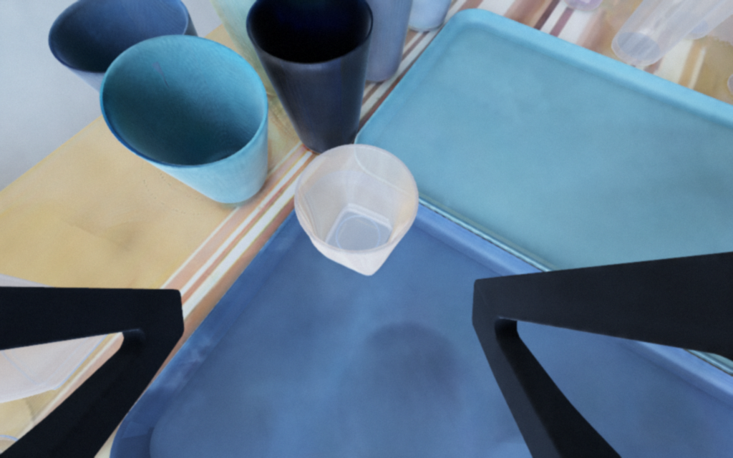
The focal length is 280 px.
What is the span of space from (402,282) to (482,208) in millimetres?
97

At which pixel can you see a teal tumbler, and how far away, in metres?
(191, 142), 0.220 metres

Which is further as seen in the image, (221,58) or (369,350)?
(369,350)

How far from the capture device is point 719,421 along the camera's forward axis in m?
0.187

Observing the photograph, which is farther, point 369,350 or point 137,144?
point 369,350

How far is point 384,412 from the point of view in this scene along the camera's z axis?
0.186 meters

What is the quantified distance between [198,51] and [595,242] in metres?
0.319

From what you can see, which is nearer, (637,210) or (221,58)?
(221,58)

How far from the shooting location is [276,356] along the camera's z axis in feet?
0.648

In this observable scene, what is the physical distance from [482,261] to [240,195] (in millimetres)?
198

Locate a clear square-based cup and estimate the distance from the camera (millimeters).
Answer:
[346,198], 221 millimeters

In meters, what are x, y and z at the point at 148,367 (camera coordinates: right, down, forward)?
(-0.056, 0.036, 0.072)

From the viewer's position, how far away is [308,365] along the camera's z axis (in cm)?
19.6

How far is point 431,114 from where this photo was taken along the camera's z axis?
0.280 meters

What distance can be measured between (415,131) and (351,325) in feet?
0.618

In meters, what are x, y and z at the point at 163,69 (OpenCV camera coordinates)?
(-0.122, -0.096, 0.168)

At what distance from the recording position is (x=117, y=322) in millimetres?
64

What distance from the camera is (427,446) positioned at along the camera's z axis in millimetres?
179

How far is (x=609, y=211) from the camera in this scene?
24.3 cm
